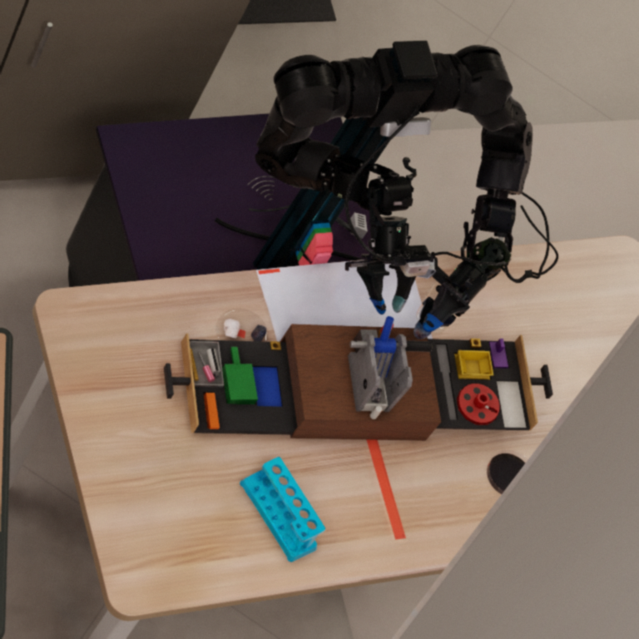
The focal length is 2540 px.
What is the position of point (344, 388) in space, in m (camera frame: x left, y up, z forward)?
(-0.043, -0.118, 4.344)

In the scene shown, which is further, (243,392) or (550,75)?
(550,75)

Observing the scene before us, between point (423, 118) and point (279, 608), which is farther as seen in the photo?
point (279, 608)

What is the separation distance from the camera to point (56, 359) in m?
4.282

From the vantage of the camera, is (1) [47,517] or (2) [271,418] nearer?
(2) [271,418]

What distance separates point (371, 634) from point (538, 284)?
0.857 meters

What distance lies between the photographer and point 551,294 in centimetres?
467.3

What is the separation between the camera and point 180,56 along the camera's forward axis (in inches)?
195.47

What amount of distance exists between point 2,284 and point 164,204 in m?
0.569

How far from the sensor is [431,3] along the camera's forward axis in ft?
19.318

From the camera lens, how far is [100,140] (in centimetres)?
479.0

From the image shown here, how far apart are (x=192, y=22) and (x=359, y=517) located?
109.7 centimetres

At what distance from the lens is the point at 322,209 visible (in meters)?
4.494

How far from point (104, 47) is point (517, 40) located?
1.375 metres

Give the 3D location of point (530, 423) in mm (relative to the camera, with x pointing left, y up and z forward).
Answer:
(-371, -184, 4462)

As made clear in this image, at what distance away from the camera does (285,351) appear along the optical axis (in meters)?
4.412

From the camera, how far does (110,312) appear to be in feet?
14.298
